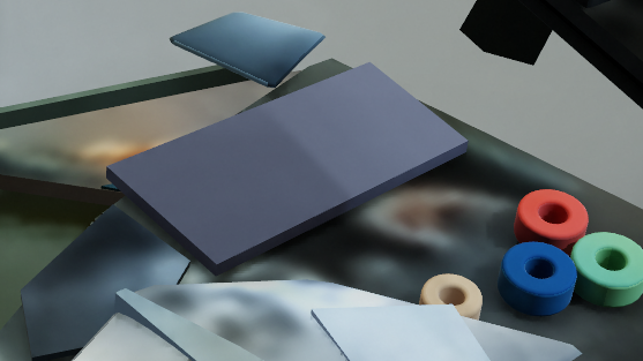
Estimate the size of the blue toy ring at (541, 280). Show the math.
Real size: about 3.5 cm
Edge pixels: (499, 269), (573, 288)
Apparent size = sqrt((573 - 499)^2 + (288 - 269)^2) = 76 px
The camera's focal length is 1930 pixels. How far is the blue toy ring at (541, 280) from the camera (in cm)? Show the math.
Distance from the camera = focal length * real size / apparent size = 1930 * 3.5 / 76 = 88.9 cm
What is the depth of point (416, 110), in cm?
99.8
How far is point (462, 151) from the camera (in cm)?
98.6
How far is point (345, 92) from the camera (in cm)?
100.3
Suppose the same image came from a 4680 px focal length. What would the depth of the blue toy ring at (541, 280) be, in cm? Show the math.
Distance from the camera = focal length * real size / apparent size = 4680 * 3.5 / 76 = 215.5 cm
